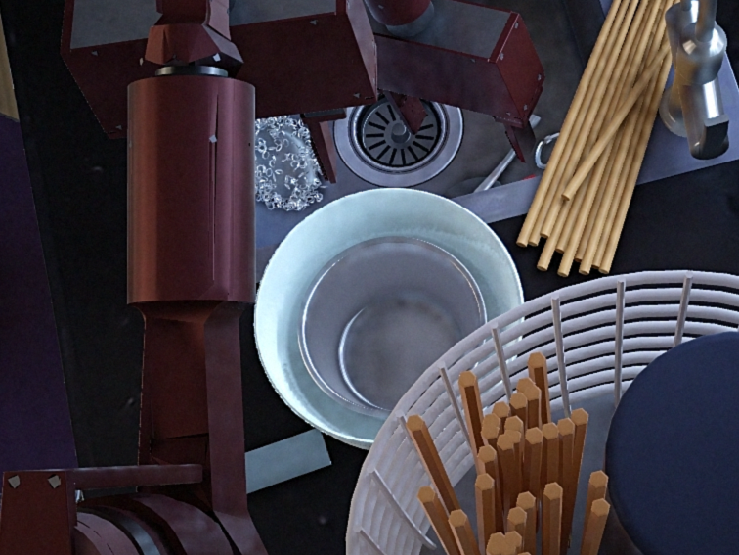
I'd like the distance from the camera to the spot at <265, 335>. Looking through the camera, the spot at <265, 335> is about 120cm away.
I'd like the distance from the camera to the wooden chopstick at <583, 215>. Looking through the camera, the wooden chopstick at <583, 215> is about 129cm away.
I'd like the distance from the camera to the silver tap at <695, 60>. Looking through the camera, the silver tap at <695, 60> is about 122cm away.
I'd like the distance from the camera to the spot at <172, 237>. Looking through the camera, the spot at <172, 237> is about 81cm away.
I'd like the distance from the camera to the spot at <367, 200>. Looking through the camera, the spot at <367, 200> is about 122cm away.
I'd like the distance from the camera to the spot at <444, 69>. Looking through the camera, the spot at <444, 69> is about 130cm away.
How do the spot at <159, 27> and the spot at <420, 329> compare, which is closer to the camera? In the comparison between the spot at <159, 27> and the spot at <420, 329>, the closer to the camera is the spot at <159, 27>.
